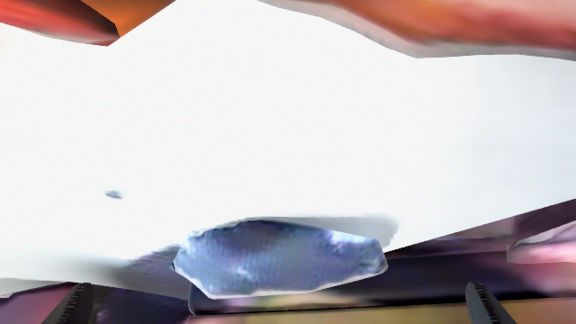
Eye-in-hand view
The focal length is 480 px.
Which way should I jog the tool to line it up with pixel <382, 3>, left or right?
Right
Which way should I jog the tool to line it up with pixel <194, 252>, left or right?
Left
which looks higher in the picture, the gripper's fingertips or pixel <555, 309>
The gripper's fingertips
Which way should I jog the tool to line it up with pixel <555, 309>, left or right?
Right
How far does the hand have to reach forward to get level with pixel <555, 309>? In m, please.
Approx. 0.12m
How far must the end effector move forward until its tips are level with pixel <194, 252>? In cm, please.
Approx. 15cm
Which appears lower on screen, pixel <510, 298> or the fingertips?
Pixel <510, 298>
